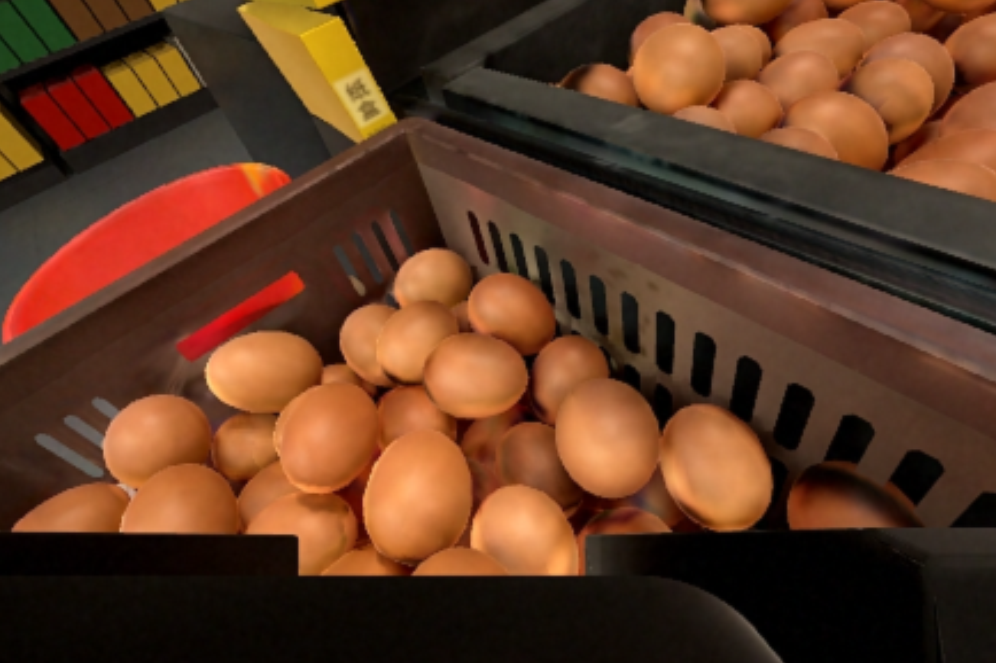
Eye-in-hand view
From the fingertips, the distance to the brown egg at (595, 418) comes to 11.4 cm.
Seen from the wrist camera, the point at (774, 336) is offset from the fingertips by 10.0 cm right.
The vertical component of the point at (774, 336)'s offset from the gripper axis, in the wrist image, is 4.2 cm up.
